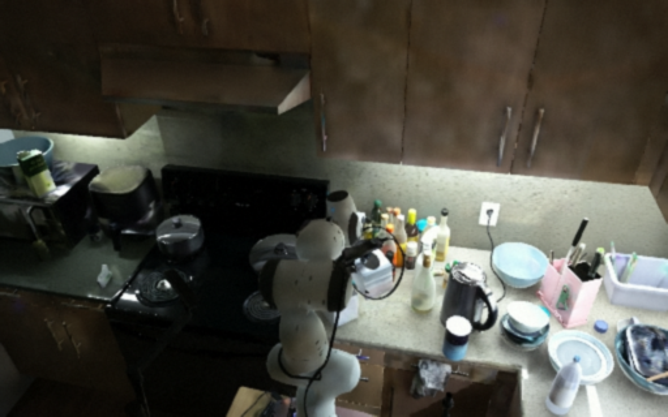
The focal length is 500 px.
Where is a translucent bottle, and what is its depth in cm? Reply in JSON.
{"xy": [424, 276], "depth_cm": 186.1}
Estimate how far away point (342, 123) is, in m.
1.690
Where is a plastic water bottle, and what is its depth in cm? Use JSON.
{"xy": [566, 383], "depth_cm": 151.3}
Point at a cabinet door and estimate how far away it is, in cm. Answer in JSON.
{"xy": [482, 86], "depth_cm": 151.5}
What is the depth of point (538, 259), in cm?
209.2
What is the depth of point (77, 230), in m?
2.313
